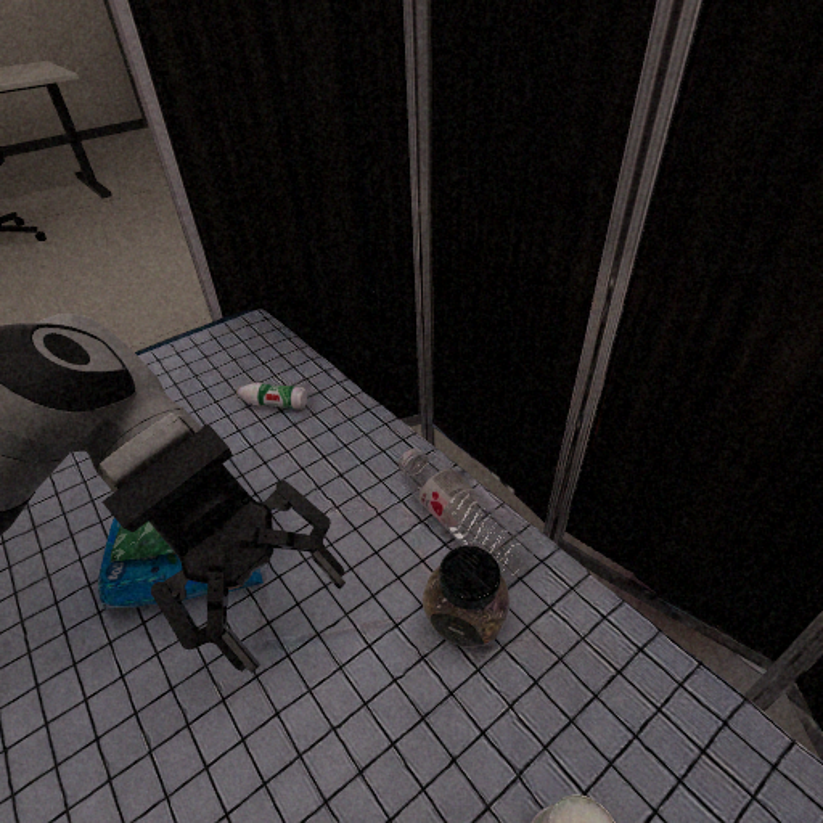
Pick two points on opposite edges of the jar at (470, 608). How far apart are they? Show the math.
True size ≈ 8.9 cm
Edges: (422, 599), (506, 616)
Size in the image = √((506 − 422)² + (616 − 599)²) = 86 px
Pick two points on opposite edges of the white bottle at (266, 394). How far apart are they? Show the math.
True size ≈ 12.2 cm
Edges: (236, 392), (306, 398)
Size in the image = √((306 − 236)² + (398 − 392)²) = 70 px
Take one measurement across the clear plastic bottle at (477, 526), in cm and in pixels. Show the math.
True size ≈ 20.2 cm
Edges: (410, 461), (523, 570)
Size in the image = √((523 − 410)² + (570 − 461)²) = 157 px
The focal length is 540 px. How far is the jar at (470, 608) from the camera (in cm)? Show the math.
Depth = focal length × true size ÷ size in the image = 540 × 8.9 ÷ 86 = 55.9 cm
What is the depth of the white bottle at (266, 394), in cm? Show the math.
Depth = focal length × true size ÷ size in the image = 540 × 12.2 ÷ 70 = 94.1 cm
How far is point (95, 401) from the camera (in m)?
0.395
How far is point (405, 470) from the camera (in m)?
0.774
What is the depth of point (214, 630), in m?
0.429
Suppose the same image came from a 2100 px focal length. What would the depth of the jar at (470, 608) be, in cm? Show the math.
Depth = focal length × true size ÷ size in the image = 2100 × 8.9 ÷ 86 = 217.3 cm
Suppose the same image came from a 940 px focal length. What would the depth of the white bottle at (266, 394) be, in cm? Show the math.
Depth = focal length × true size ÷ size in the image = 940 × 12.2 ÷ 70 = 163.8 cm
